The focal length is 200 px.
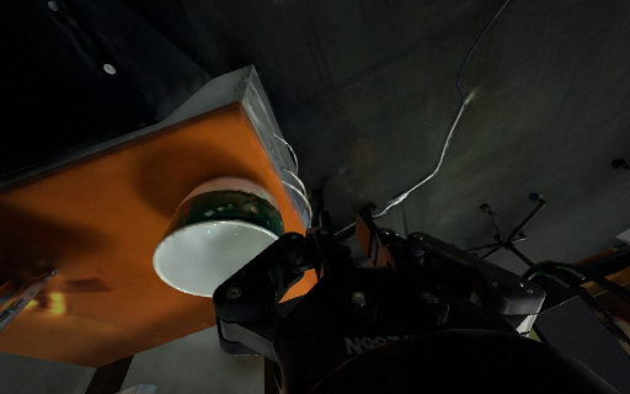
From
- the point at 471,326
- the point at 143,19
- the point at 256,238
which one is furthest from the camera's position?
the point at 143,19

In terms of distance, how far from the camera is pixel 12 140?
0.895 feet

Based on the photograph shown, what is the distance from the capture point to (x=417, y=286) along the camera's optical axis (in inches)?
3.00

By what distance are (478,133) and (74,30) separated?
134.4 centimetres

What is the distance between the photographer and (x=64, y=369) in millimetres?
654

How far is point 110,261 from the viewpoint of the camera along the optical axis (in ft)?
0.900

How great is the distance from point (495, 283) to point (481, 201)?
166.4cm

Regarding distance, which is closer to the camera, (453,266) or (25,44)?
(453,266)

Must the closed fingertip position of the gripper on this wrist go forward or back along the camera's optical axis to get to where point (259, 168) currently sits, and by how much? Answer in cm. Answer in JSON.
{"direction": "forward", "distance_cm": 6.3}

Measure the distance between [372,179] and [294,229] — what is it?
0.812 m

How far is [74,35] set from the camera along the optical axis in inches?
8.93

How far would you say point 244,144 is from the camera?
0.215 metres

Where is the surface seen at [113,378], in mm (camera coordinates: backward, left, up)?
(-607, 610, -551)

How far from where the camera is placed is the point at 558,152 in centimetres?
121.9

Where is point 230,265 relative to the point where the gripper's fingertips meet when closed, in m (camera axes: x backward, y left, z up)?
(-0.081, 0.130, -0.066)

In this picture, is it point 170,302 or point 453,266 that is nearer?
point 453,266

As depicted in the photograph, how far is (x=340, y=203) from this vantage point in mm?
1100

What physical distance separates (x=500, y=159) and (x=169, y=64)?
1.548 m

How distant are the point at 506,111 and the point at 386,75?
2.237 feet

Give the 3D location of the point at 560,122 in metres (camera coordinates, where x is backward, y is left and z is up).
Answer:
(-1.075, -1.319, 0.400)

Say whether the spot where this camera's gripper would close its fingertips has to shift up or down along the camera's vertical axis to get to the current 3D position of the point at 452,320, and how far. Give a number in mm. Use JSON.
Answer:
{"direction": "down", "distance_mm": 22}

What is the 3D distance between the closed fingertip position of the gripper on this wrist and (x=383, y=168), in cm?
91.4

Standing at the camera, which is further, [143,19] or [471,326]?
[143,19]

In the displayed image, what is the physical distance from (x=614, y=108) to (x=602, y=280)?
939 mm

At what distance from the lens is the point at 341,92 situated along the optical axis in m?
0.751

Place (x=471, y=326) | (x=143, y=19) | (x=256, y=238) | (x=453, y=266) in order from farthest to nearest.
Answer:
1. (x=143, y=19)
2. (x=256, y=238)
3. (x=453, y=266)
4. (x=471, y=326)

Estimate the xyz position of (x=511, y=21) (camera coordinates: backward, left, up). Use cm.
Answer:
(-72.3, -71.0, 63.4)
